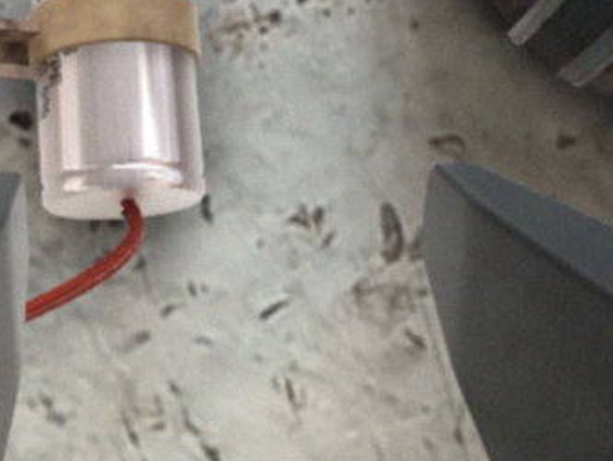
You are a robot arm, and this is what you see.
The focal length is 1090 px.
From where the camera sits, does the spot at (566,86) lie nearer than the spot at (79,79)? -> no
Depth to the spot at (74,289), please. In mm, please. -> 183 millimeters
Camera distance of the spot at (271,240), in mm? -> 210 millimeters
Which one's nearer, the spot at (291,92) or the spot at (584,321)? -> the spot at (584,321)
